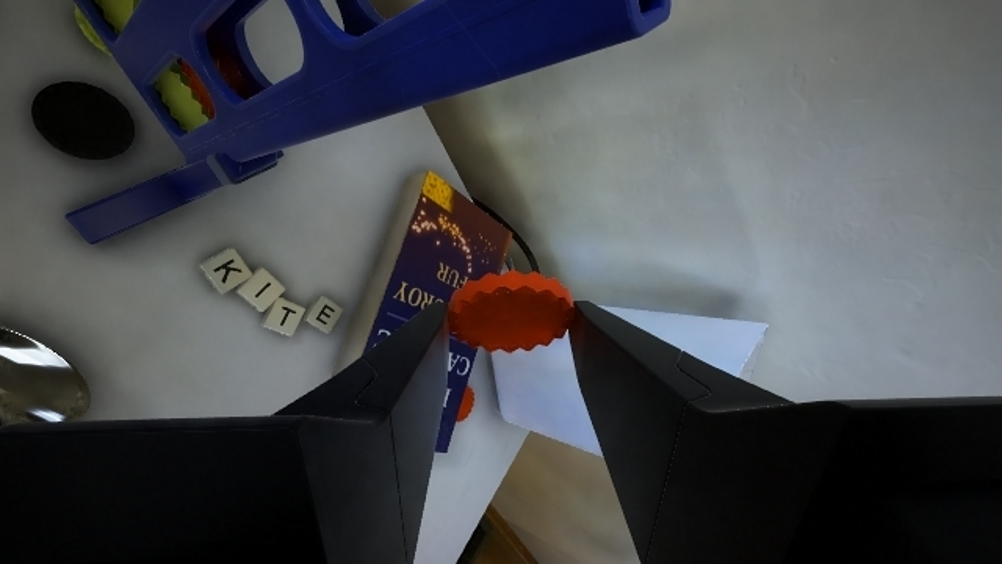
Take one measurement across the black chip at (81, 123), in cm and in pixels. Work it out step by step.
True size: about 3.3 cm
Opposite edges: (71, 156), (94, 86)
Size in pixels = sqrt((94 - 71)^2 + (156 - 86)^2) = 74 px
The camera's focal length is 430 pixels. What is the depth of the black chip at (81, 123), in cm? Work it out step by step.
Distance = focal length * true size / size in pixels = 430 * 3.3 / 74 = 19.2 cm
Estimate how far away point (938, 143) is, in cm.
22.3
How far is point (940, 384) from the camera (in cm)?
30.7
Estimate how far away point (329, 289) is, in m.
0.286
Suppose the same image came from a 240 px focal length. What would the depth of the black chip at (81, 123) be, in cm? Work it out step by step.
Distance = focal length * true size / size in pixels = 240 * 3.3 / 74 = 10.7 cm
